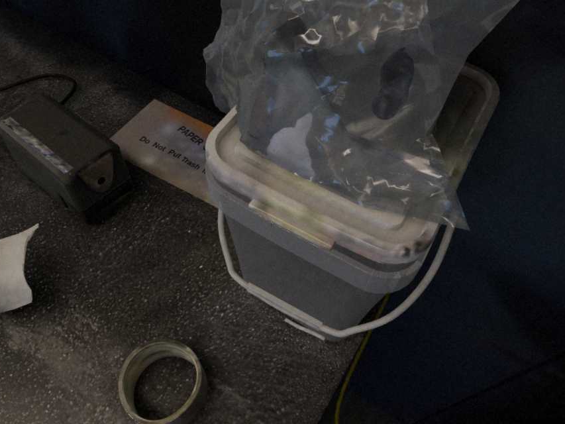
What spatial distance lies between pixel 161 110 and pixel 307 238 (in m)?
0.482

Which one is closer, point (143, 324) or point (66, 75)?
point (143, 324)

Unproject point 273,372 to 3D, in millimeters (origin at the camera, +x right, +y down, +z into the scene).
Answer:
(-10, 179, 478)

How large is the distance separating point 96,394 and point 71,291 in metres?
0.131

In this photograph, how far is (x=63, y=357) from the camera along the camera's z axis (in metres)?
0.470

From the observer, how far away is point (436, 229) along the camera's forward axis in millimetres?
295

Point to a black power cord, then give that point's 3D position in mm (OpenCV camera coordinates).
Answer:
(22, 81), at (-440, -220, 706)

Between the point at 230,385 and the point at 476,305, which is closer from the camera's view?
the point at 230,385

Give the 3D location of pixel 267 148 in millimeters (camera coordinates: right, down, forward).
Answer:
(-11, -48, 319)

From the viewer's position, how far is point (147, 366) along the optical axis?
1.546 feet

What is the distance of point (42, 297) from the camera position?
507mm

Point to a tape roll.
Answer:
[132, 371]

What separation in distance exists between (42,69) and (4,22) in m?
0.176

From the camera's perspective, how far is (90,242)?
0.553m

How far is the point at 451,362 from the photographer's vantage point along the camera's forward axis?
33.25 inches

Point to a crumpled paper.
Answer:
[4, 286]

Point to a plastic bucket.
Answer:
(335,284)

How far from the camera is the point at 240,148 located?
0.333 m

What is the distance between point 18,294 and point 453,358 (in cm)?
74.2

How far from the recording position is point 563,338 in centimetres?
61.9

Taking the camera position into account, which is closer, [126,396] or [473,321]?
[126,396]
